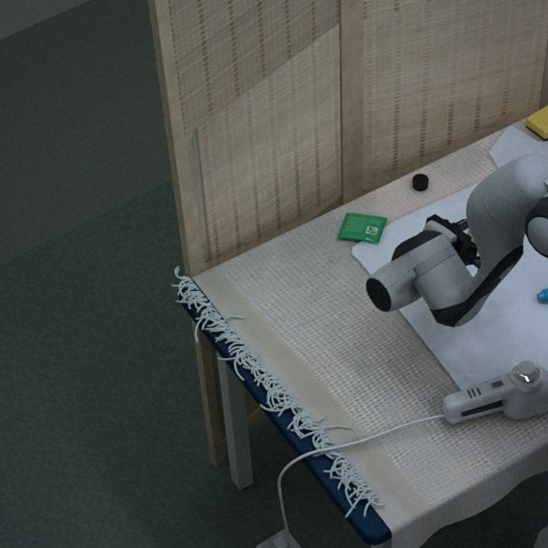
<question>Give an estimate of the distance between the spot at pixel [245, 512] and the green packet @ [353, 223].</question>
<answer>2.7 ft</answer>
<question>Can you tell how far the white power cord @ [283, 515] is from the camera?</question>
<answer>9.1 ft</answer>
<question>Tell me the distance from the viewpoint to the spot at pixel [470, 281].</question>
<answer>8.2 ft</answer>
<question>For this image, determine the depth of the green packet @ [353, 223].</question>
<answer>9.9 ft</answer>
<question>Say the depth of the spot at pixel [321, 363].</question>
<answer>9.2 ft</answer>
